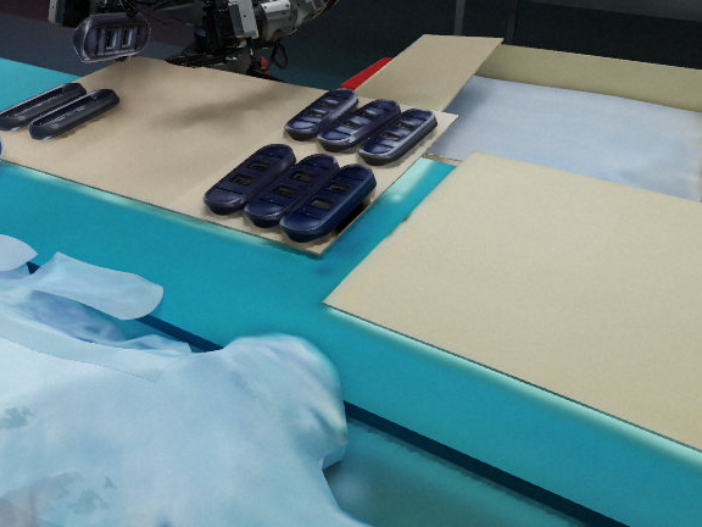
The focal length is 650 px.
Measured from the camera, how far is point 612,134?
1183 millimetres

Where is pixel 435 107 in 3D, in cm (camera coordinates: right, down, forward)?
(13.6, -25.0, 105.8)

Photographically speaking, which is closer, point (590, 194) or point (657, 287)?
point (657, 287)

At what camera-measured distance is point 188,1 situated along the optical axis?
853 mm

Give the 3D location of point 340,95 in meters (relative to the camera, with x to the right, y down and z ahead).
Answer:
(-0.016, -0.245, 0.954)

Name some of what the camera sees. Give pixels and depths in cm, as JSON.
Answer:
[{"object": "crumpled bag", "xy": [279, 375], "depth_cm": 50.5}, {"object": "plastic bag", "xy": [79, 284], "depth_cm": 58.8}, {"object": "tan cardboard sheet", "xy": [562, 245], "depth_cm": 68.1}]

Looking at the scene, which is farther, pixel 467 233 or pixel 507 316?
pixel 467 233

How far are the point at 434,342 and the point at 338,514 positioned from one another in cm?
18.6

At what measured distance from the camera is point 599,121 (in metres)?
1.22

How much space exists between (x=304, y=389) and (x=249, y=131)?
501mm

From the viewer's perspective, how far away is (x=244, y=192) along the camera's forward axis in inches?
28.59

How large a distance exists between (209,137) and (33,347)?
0.51 meters

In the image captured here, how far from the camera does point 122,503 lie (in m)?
0.37

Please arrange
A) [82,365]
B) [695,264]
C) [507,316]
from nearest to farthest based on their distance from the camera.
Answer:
[82,365] < [507,316] < [695,264]

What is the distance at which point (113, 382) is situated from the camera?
0.43 metres

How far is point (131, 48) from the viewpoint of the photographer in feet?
2.91

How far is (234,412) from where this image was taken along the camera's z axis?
0.46 meters

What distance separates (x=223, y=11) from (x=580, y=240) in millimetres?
543
